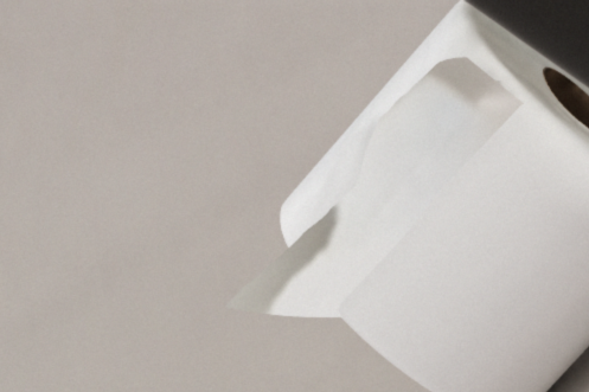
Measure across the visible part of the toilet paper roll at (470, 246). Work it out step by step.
Physical span ≈ 11.4 cm
Edge pixels: (342, 134), (587, 347)
Apparent span = √((587 - 342)² + (347 - 134)²) = 325 px
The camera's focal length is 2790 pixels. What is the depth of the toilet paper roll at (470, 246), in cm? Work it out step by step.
Distance = focal length · physical span / apparent span = 2790 · 11.4 / 325 = 97.9 cm
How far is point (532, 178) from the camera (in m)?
0.938
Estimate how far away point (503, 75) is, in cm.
94.0
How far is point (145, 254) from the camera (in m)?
1.347
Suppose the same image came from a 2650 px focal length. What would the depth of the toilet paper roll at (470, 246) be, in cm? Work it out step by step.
Distance = focal length · physical span / apparent span = 2650 · 11.4 / 325 = 93.0 cm
